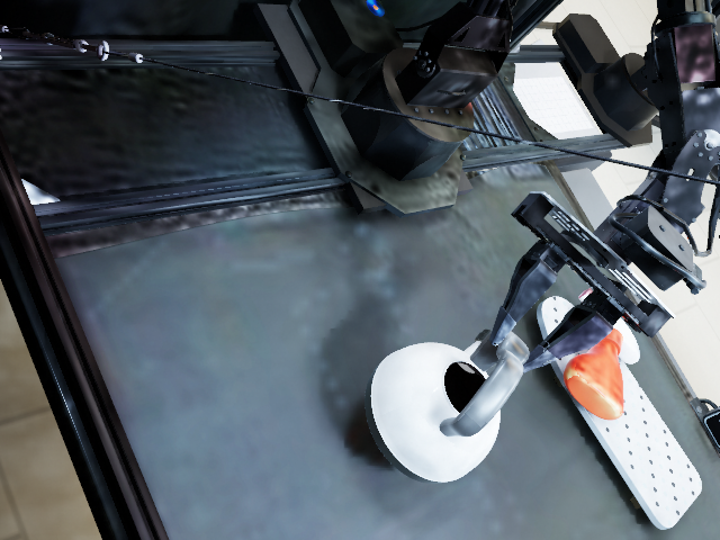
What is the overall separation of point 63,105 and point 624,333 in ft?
2.144

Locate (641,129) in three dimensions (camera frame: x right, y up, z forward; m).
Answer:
(0.441, 0.219, 1.320)

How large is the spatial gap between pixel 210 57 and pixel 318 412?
0.384 meters

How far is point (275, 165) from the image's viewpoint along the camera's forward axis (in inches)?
34.32

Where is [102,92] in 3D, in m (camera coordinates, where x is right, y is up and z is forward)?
(-0.241, 0.166, 0.791)

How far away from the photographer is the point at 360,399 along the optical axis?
78.7 centimetres

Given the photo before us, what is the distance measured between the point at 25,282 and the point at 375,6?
0.525m

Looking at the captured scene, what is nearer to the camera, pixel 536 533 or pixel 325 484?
pixel 325 484

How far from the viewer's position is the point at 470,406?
650mm

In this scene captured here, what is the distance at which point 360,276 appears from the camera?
863 mm

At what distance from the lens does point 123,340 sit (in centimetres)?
68.0

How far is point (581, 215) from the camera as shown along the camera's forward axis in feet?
3.790

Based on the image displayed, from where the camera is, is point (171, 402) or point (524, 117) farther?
point (524, 117)

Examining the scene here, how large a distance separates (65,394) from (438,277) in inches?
17.12

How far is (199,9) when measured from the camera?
0.916 metres

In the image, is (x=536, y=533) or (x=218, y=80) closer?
(x=536, y=533)

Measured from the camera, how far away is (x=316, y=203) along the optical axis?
0.880 meters
